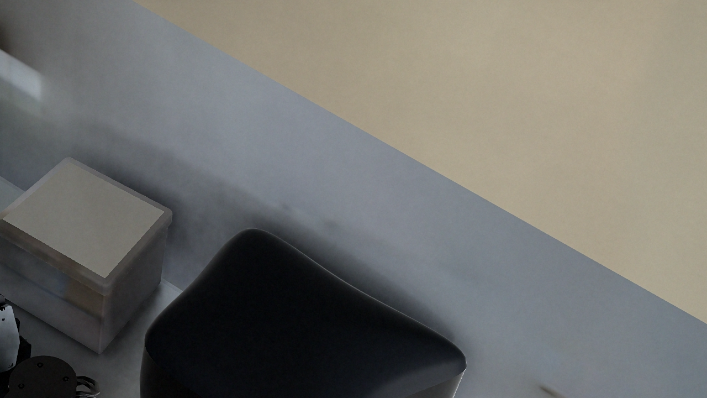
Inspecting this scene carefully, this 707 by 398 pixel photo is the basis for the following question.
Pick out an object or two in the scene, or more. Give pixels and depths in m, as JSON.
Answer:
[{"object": "white box", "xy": [64, 226], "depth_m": 1.264}]

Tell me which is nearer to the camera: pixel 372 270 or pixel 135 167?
pixel 372 270

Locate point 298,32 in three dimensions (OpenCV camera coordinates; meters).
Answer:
(-0.049, -0.147, 1.107)

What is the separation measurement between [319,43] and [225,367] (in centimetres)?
29.8

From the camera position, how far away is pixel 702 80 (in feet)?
3.024

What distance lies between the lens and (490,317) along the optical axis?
1.175 m

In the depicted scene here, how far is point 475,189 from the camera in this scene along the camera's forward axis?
1.098 metres

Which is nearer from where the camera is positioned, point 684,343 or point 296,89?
point 684,343

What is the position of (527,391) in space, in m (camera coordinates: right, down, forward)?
(0.168, 0.185, 1.204)

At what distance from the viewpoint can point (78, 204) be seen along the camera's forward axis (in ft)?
4.226

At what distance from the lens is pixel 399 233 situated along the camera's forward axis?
117.8cm

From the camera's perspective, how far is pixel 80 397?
3.496ft

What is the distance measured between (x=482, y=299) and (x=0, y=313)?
438 mm

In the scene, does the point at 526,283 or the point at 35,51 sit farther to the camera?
the point at 35,51

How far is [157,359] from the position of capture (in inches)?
44.27

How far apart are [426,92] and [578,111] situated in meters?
0.139

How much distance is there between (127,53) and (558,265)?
0.475 m

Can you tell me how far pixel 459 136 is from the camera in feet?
3.525
